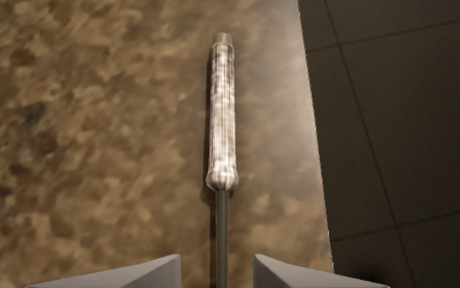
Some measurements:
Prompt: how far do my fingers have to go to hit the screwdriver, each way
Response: It needs 0.1 inches to the right, 1.0 inches up and 1.8 inches forward.

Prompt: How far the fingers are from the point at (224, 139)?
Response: I estimate 2.4 inches.

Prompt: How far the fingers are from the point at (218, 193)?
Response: roughly 1.7 inches

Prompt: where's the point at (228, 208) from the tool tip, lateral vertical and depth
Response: The point at (228, 208) is 0.1 inches to the right, 0.3 inches up and 1.6 inches forward.

